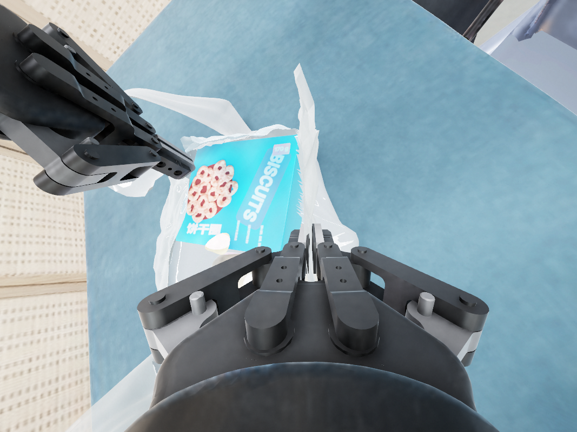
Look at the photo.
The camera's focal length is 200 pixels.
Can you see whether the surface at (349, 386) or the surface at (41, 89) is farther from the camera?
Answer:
the surface at (41, 89)
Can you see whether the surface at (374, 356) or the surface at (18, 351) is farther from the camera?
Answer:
the surface at (18, 351)
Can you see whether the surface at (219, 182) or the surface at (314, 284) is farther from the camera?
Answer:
the surface at (219, 182)
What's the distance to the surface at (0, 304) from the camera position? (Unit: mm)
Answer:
573 millimetres
